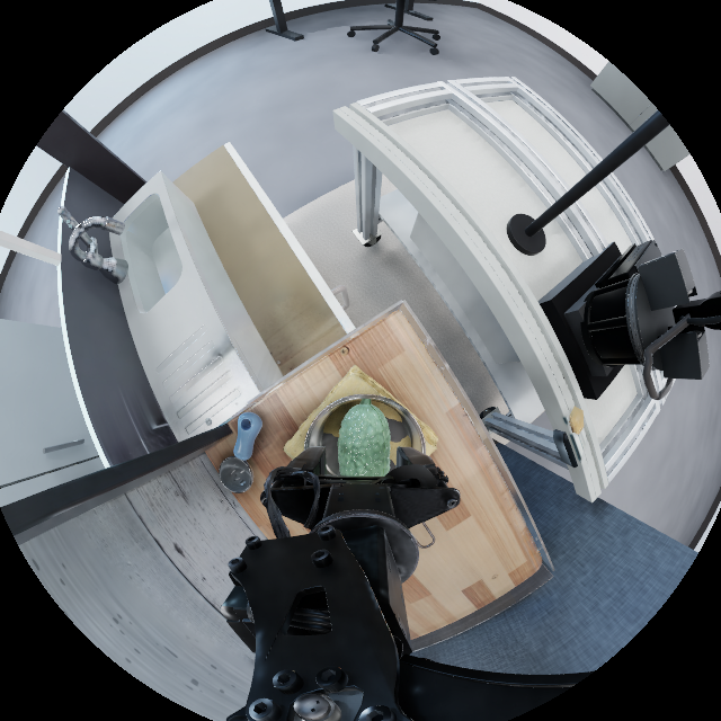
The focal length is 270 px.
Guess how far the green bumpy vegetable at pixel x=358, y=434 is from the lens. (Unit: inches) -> 7.5 inches
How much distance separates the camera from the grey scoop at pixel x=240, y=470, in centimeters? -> 23.4 centimeters
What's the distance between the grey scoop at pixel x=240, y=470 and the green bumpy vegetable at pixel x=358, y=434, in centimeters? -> 13.8 centimeters
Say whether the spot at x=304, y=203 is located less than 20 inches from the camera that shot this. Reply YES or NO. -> NO
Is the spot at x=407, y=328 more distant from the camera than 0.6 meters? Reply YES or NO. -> NO
